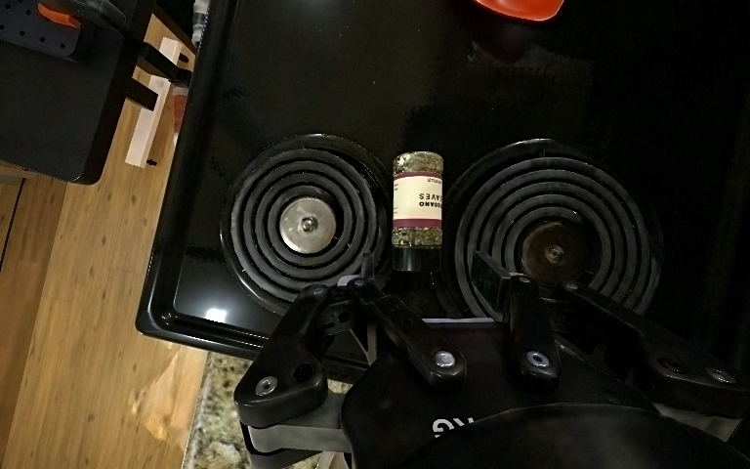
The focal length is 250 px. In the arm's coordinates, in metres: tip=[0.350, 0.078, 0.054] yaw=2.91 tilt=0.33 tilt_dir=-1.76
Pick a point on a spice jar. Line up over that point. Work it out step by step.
Spice jar: pixel (426, 204)
Spot straight below the gripper: (413, 257)
Gap right in the image ≈ 0.011 m
Gap up in the image ≈ 0.044 m
Image right, in the arm's axes = (cos(yaw), sin(yaw)) = (cos(2.91), sin(2.91)) = (-0.973, 0.230)
Image up, in the arm's axes = (-sin(yaw), cos(yaw)) = (-0.230, -0.973)
Move = gap right · image right + gap up · image up = 0.011 · (-0.973, 0.230) + 0.044 · (-0.230, -0.973) = (-0.021, -0.040) m
Target = tip + move = (0.350, 0.078) + (-0.021, -0.040) = (0.329, 0.038) m
Distance to move = √((-0.021)² + (-0.040)²) = 0.045 m
Lined up before moving (within 0.02 m)? 0.045 ≥ 0.02, so no
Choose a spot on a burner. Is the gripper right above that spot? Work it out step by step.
Burner: pixel (312, 217)
Spot straight below the gripper: (413, 257)
Gap right in the image ≈ -0.092 m
Gap up in the image ≈ 0.036 m
Image right, in the arm's axes = (cos(yaw), sin(yaw)) = (cos(2.91), sin(2.91)) = (-0.973, 0.230)
Image up, in the arm's axes = (-sin(yaw), cos(yaw)) = (-0.230, -0.973)
Move = gap right · image right + gap up · image up = -0.092 · (-0.973, 0.230) + 0.036 · (-0.230, -0.973) = (0.081, -0.056) m
Target = tip + move = (0.350, 0.078) + (0.081, -0.056) = (0.431, 0.022) m
Distance to move = √(0.081² + (-0.056)²) = 0.098 m
Lined up (within 0.02 m)? 0.098 ≥ 0.02, so no
